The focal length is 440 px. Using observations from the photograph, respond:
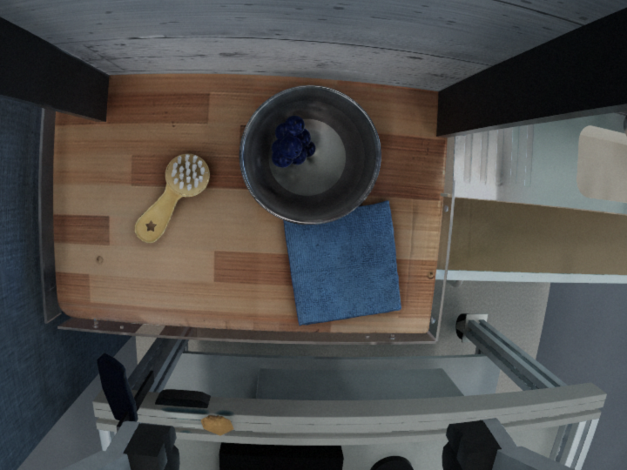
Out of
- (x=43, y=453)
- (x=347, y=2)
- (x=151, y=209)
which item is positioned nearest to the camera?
(x=347, y=2)

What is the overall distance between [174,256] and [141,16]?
239mm

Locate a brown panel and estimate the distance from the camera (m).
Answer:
(457, 278), 0.512 m

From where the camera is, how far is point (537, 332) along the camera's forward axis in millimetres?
1014

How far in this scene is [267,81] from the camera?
0.390m

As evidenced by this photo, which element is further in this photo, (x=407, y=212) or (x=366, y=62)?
(x=407, y=212)

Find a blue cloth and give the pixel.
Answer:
(356, 281)

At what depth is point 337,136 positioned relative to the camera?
0.402 metres

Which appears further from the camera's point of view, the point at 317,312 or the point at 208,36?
the point at 317,312

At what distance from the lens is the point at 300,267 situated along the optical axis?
0.410 metres

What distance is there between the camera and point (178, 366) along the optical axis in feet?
2.490

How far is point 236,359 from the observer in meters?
0.764

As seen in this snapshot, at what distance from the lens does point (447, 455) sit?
11.3 centimetres

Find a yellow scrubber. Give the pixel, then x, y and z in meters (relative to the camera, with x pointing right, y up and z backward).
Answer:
(193,178), at (-0.107, 0.051, -0.384)

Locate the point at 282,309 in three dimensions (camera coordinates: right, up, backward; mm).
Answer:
(-30, -72, -423)

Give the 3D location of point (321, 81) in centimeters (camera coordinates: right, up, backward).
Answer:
(0.8, 14.3, -39.4)

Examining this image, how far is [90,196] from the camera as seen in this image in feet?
1.288

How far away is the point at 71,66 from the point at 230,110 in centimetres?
15.0

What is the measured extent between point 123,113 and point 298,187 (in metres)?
0.184

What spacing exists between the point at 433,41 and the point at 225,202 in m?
0.237

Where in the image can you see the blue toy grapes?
(298, 139)
